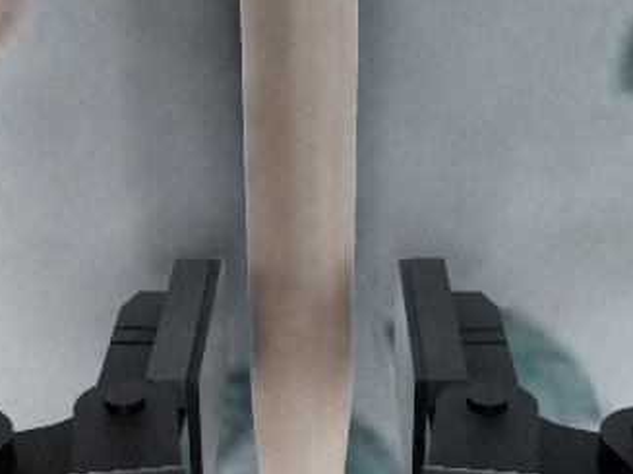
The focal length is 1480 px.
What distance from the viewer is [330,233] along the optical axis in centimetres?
20.7

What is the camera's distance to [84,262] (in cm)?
22.4

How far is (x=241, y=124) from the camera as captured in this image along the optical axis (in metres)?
0.215

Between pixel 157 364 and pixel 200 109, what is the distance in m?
0.046

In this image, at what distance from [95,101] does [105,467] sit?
0.069 meters

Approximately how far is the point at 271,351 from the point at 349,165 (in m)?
0.030

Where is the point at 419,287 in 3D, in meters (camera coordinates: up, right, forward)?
(-0.007, 0.014, 0.202)

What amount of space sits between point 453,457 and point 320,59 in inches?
2.33

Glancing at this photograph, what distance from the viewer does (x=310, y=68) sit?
19.5cm

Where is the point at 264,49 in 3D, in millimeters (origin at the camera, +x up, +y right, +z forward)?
(25, -7, 195)

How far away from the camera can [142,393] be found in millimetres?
172

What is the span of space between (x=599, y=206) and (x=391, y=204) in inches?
1.22

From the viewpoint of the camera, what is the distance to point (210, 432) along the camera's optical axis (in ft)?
0.637

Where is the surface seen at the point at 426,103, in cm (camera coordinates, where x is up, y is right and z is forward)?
(1.9, 1.6, 21.3)

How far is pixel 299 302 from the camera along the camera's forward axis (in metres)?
0.210

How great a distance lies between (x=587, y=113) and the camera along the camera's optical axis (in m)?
0.214

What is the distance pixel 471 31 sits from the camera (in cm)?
20.9
